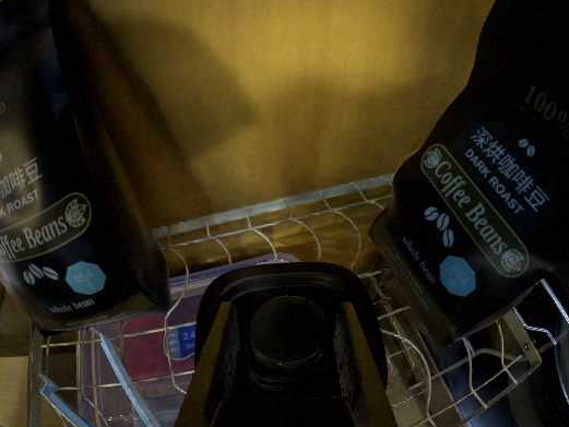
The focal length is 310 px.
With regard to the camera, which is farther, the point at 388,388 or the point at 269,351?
the point at 388,388

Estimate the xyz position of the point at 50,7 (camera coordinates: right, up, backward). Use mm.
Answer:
(-129, 113, -106)

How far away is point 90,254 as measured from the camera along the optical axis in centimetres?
15.2

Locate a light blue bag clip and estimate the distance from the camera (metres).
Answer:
(135, 401), 0.152 metres

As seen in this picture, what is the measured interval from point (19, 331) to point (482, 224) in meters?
0.596

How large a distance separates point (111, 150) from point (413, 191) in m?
0.202

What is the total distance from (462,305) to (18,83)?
0.281 meters

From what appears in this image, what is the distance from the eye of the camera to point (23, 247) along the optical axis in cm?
13.1

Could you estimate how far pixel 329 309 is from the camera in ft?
0.673

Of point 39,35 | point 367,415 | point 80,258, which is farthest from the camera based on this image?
point 80,258

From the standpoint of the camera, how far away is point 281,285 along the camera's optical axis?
218mm

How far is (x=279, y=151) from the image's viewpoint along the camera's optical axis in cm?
25.0

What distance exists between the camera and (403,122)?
0.264 m

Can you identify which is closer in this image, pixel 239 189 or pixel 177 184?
pixel 177 184

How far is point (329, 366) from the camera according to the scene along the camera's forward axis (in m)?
0.171

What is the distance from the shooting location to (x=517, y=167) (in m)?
0.128

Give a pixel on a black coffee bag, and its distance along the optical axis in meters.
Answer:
(0, 98), 0.105 meters

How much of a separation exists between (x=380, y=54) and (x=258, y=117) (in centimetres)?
10.7

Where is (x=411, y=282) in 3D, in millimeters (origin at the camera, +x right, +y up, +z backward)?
(89, -49, -199)
